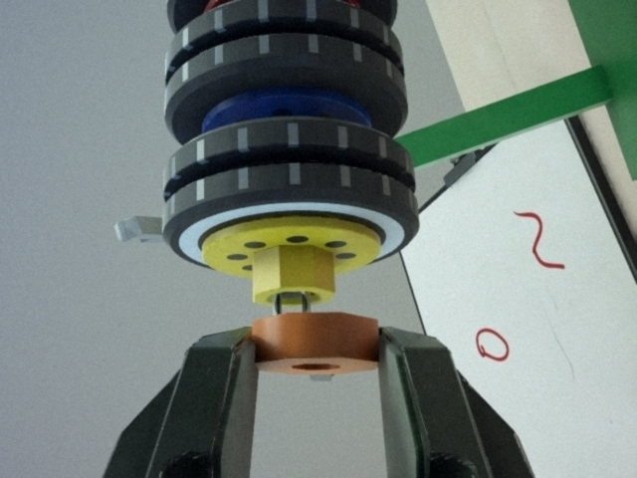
if the hand moves 8 cm straight ahead, does it still fall short of the yellow hub located at (293, 266)
Answer: Nope
How far above or below the gripper's pointing line does the tyre located at (337, 48) sit in the in-hand camera? (in cm) Answer in a sentence.
Answer: Measured in the wrist cam image, the tyre located at (337, 48)'s vertical distance from the end effector's aim line is 4.7 cm up.
Estimate how far from the lens the tyre located at (337, 48) is. (in cm) Answer in a sentence.
Answer: Seen from the camera, the tyre located at (337, 48) lies at a depth of 18.4 cm.
Estimate the left/right move needed to align the gripper with the yellow hub located at (293, 266). (in cm) Answer in a sentence.
Answer: The side offset from the fingertips to the yellow hub located at (293, 266) works out to 0.7 cm left.
How far should the hand move laterally to line up with the tyre located at (337, 48)? (in cm) Answer in a sentence.
Answer: The left-right offset of the tyre located at (337, 48) with respect to the end effector is 0.5 cm right.
